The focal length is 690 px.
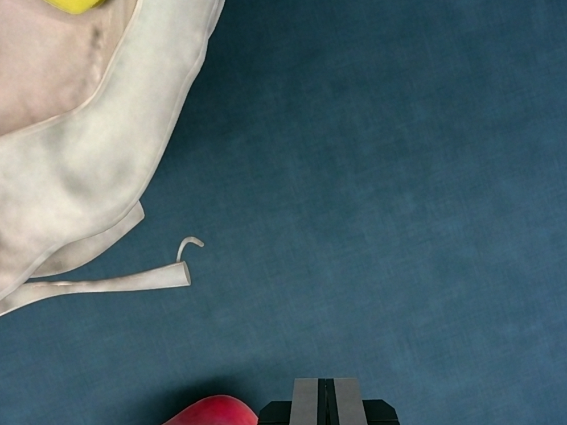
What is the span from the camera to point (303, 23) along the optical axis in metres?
0.300

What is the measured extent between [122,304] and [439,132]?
161 millimetres

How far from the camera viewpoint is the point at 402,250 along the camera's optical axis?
0.318 meters

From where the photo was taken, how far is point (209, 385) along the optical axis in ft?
1.029

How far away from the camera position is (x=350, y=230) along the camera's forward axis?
0.314m

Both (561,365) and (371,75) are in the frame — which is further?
(561,365)

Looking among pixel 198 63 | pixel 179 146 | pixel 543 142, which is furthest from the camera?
pixel 543 142

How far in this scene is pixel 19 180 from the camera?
16.5cm

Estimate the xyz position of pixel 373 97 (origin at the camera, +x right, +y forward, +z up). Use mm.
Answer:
(40, 308, 51)

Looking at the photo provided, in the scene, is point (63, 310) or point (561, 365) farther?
point (561, 365)

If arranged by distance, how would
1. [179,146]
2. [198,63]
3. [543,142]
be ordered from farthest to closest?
1. [543,142]
2. [179,146]
3. [198,63]

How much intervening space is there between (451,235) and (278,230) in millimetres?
80

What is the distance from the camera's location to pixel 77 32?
0.263m

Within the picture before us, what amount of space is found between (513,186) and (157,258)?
16.6 centimetres

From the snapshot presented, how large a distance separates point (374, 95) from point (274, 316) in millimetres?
109

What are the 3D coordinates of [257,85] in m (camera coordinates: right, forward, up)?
(-0.011, 0.300, 0.055)

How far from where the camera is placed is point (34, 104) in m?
0.265

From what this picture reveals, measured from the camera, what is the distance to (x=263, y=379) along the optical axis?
1.039 feet

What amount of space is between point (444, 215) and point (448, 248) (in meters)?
0.016

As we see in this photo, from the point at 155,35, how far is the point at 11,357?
192 millimetres

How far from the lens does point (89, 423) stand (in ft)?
1.011

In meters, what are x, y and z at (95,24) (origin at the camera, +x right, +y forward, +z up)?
(-0.071, 0.262, 0.071)

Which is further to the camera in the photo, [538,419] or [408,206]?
[538,419]
